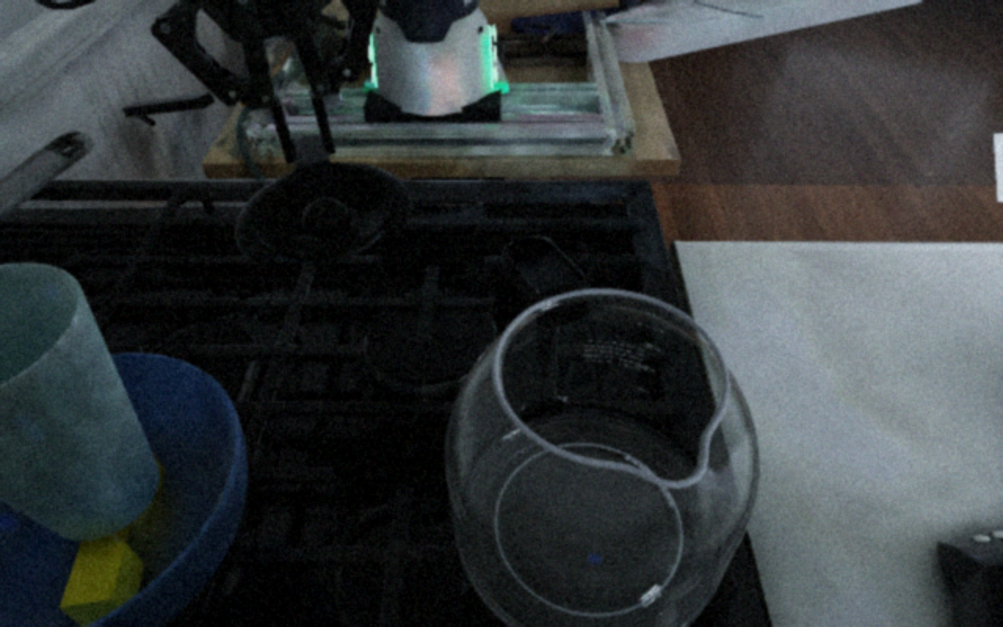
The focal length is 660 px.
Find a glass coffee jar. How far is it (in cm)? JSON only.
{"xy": [608, 391], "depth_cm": 40.3}
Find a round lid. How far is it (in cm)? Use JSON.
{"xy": [267, 210], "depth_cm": 40.3}
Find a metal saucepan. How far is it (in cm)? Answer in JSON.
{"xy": [13, 195], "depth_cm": 44.6}
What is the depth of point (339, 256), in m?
0.374
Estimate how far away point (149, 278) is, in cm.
62.8
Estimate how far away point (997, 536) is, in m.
0.378
